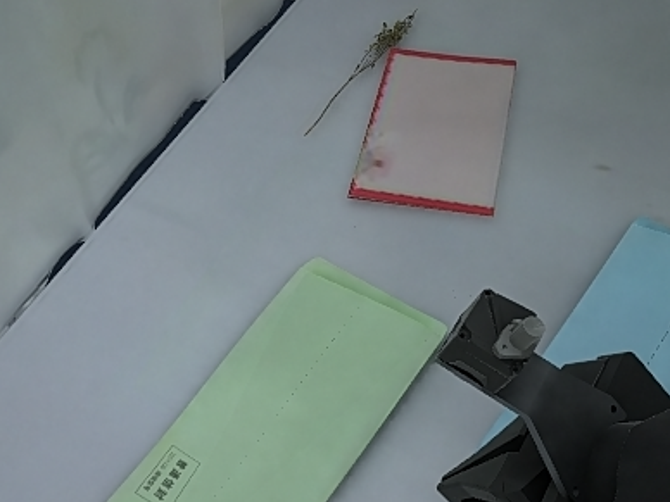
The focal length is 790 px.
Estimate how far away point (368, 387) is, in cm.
49.5
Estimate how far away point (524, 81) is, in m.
0.642
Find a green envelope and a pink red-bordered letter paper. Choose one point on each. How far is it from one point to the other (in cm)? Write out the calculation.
Green envelope: at (303, 409), depth ~ 49.2 cm
Pink red-bordered letter paper: at (415, 138), depth ~ 61.8 cm
Offset across the image ~ 22.5 cm
Depth offset = 61.8 - 49.2 = 12.6 cm
Straight-line distance = sqrt(offset across the image**2 + depth offset**2) = sqrt(22.5**2 + 12.6**2) = 25.8 cm
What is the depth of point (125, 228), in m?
0.609
